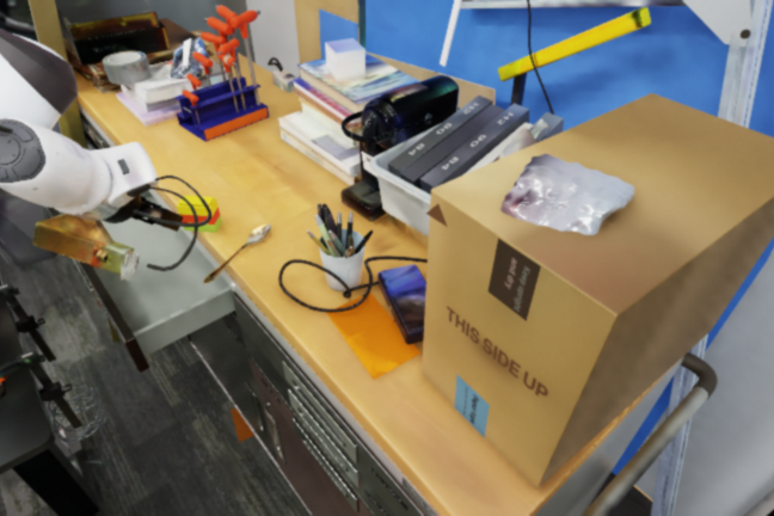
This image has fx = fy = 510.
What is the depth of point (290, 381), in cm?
86.9
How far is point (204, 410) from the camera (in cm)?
174.5
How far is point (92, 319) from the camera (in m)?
2.042
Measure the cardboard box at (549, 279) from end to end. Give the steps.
Physical span ~ 51.0 cm
Endpoints: (433, 386), (725, 119)
Span in the image = sqrt((725 - 433)**2 + (386 - 119)**2) = 396 px
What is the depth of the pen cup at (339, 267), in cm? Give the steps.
Physical span ~ 5.9 cm
Endpoints: (324, 268), (361, 266)
Span in the image = sqrt((361 - 324)**2 + (268 - 266)**2) = 37 px
Distance = focal length * physical span / span in the image = 510 * 5.9 / 37 = 81.3 cm
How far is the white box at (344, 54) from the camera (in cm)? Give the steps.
Physical span ~ 8.7 cm
Endpoints: (344, 39), (346, 79)
Span in the image = sqrt((346 - 344)**2 + (79 - 39)**2) = 40 px
Distance = focal length * physical span / span in the image = 510 * 8.7 / 40 = 110.9 cm
